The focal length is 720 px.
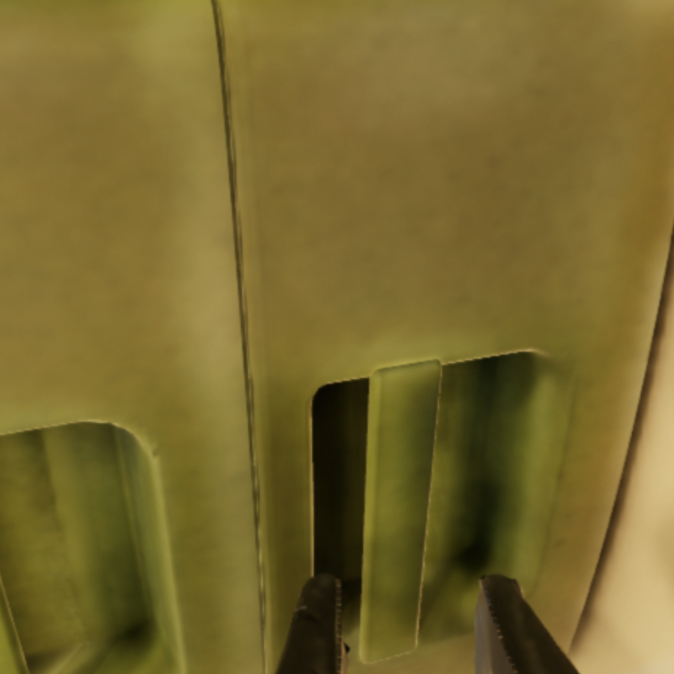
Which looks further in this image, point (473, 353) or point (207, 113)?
point (473, 353)

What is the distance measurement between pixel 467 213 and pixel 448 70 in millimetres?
18

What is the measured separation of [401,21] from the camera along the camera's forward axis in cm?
8.2

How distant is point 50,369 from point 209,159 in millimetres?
32

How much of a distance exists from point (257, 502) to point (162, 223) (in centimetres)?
4.5

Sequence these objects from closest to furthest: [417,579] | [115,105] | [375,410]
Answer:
[115,105]
[375,410]
[417,579]

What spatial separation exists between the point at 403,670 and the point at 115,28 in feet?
0.39

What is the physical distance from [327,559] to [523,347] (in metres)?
0.06

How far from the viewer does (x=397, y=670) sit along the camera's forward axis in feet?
0.45

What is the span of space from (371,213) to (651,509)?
75 millimetres

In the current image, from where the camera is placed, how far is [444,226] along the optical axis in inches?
3.66

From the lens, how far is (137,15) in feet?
0.25

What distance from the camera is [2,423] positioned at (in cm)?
8.7

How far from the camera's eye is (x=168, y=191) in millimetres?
81

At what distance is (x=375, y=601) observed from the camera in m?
0.12

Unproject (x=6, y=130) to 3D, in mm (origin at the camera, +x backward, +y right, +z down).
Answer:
(-74, -35, -22)

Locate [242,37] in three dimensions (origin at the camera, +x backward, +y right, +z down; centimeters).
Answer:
(-7.8, -1.0, -3.3)

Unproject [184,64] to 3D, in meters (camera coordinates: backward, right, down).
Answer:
(-0.077, -0.017, -0.030)

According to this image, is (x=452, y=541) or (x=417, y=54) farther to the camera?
(x=452, y=541)

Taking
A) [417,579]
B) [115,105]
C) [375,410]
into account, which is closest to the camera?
[115,105]

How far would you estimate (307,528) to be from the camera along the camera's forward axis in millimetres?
109

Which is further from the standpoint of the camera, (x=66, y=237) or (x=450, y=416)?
(x=450, y=416)

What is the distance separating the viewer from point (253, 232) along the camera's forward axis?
0.09 meters
